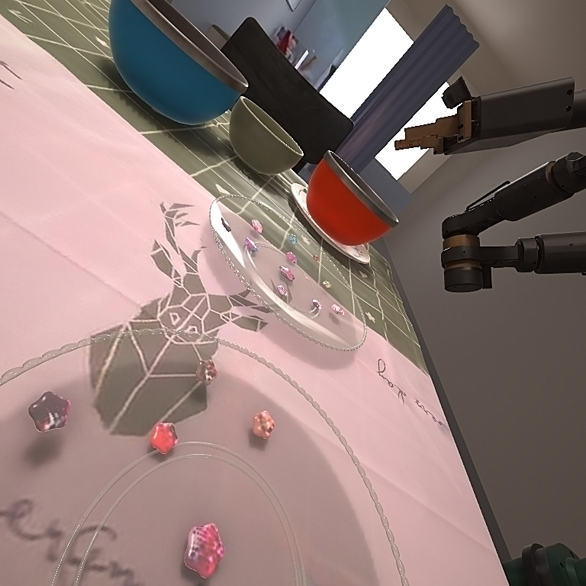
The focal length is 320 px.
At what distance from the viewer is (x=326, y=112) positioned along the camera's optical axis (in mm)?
912

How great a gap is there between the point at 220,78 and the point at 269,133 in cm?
7.4

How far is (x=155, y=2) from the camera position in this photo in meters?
0.303

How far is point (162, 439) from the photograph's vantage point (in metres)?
0.099

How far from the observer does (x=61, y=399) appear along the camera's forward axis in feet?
0.269

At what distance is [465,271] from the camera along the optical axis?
0.600 meters

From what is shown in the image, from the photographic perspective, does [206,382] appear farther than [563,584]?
No

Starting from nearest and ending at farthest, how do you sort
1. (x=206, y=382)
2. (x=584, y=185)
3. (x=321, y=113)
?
(x=206, y=382) → (x=584, y=185) → (x=321, y=113)

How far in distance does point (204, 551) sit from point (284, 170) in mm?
360

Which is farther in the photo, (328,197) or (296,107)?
(296,107)

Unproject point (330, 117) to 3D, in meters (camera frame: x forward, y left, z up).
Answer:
(0.913, -0.104, 0.496)

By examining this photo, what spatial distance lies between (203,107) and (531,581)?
571 mm

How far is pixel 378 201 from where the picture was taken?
445 mm

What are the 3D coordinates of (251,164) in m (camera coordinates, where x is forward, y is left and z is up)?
(0.364, 0.047, 0.145)

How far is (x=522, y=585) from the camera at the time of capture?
1.134 ft

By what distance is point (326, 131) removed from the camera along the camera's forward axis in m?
0.920

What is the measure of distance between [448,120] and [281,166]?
20.0 cm
